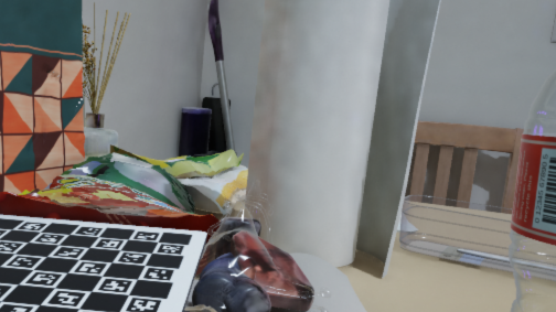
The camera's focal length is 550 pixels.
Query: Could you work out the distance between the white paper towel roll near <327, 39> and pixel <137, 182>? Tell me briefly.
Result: Best guess: 0.272 m.
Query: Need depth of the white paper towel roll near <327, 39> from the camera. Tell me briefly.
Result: 0.469 m or so.
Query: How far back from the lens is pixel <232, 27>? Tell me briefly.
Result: Depth: 1.634 m.
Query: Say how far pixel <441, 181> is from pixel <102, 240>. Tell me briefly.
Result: roughly 1.276 m
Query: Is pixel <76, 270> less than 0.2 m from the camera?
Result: No
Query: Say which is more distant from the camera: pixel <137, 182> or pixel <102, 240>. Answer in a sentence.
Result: I think pixel <137, 182>.
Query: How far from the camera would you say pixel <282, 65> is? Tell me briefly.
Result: Around 0.482 m.
